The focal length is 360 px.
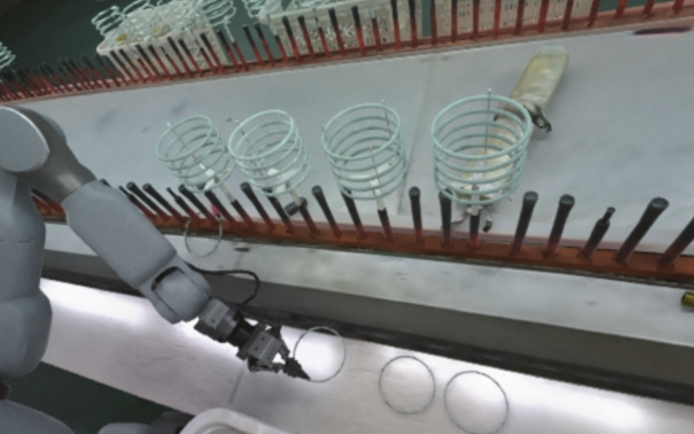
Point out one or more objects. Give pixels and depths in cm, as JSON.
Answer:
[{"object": "red peg rack", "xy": [335, 236], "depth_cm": 73.2}, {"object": "white basket", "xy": [231, 430], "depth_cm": 65.1}, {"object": "coil", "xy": [379, 186], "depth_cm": 50.8}, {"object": "wrapped roll", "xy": [536, 86], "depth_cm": 77.8}]

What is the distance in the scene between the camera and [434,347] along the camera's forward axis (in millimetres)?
769

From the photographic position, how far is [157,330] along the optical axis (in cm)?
95.5

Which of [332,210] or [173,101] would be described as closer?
[332,210]

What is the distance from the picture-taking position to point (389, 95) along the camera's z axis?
3.276 feet

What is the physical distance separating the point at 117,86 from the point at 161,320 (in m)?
1.114

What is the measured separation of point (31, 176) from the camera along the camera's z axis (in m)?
0.509

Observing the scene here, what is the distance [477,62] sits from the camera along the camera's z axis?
0.987 metres

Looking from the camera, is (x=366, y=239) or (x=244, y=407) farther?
(x=244, y=407)

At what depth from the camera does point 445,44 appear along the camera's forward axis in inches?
41.55

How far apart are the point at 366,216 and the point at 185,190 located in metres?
0.387

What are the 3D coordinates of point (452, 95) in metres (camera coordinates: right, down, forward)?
(0.256, -0.299, 0.933)

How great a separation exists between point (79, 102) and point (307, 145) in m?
1.286

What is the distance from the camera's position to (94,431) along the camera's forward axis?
1.533 m

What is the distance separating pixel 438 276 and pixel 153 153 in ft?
3.208

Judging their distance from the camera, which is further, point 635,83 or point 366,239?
point 635,83

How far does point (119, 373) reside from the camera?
902mm

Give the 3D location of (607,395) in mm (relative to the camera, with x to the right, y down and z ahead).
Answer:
(448, 312, 652)
